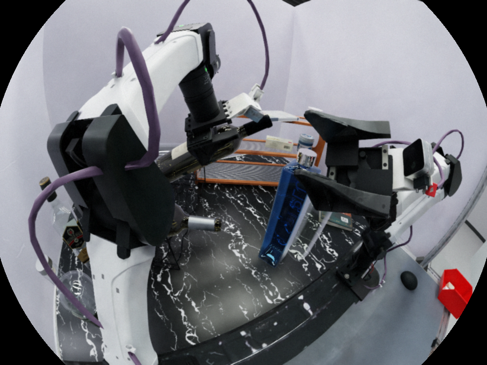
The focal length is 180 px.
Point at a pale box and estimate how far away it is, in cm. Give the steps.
Pixel: (275, 143)
Opposite edges: (265, 141), (292, 145)
Apparent size = √((292 − 265)² + (145 − 141)²) = 27 px
Real size ≈ 11.0 cm
Distance = focal length × real size / apparent size = 180 × 11.0 / 27 = 73.3 cm
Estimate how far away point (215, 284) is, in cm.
37.0
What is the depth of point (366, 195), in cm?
16.2
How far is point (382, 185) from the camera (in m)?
0.168
